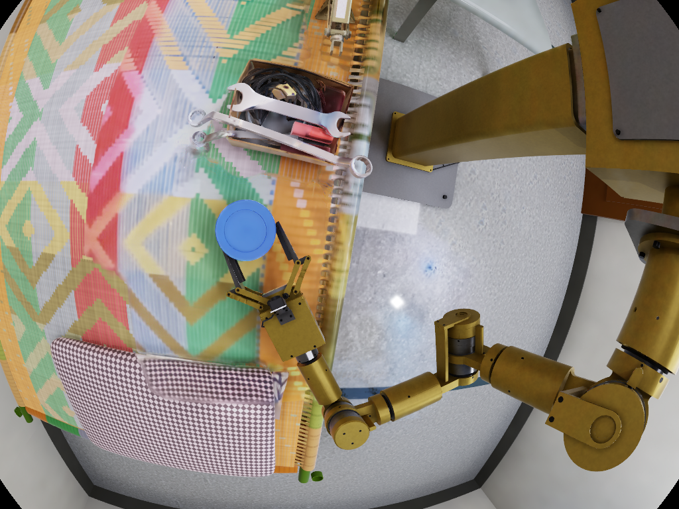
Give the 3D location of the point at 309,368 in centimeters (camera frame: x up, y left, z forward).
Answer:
(-19.7, 5.1, 45.5)

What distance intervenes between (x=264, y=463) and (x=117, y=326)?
0.50 m

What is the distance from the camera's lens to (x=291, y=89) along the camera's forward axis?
0.39 metres

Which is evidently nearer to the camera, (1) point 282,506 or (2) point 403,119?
(2) point 403,119

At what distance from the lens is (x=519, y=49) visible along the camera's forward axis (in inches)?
39.62

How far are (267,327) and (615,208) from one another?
190.6 centimetres

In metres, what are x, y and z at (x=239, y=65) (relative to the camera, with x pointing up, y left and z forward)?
(0.367, 0.195, 0.434)

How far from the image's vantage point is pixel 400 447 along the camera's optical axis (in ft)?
4.49

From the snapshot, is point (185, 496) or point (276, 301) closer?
point (276, 301)

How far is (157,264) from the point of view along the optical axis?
1.580ft

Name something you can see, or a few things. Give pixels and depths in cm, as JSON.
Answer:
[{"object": "maroon checked pillow", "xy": [196, 423], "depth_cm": 49.3}, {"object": "long silver ring spanner", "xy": [339, 162], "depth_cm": 43.0}, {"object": "black coiled cable", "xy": [287, 76], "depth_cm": 38.4}, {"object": "large silver open-end spanner", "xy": [249, 103], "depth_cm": 38.0}]

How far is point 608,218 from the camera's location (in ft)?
3.77

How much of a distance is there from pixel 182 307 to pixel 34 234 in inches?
17.80

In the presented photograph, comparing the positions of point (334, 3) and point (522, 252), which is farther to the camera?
point (522, 252)

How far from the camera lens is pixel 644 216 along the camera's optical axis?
0.17 meters

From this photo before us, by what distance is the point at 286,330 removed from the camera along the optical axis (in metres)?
0.45

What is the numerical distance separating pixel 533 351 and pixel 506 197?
108.6cm

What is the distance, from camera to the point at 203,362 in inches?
20.42
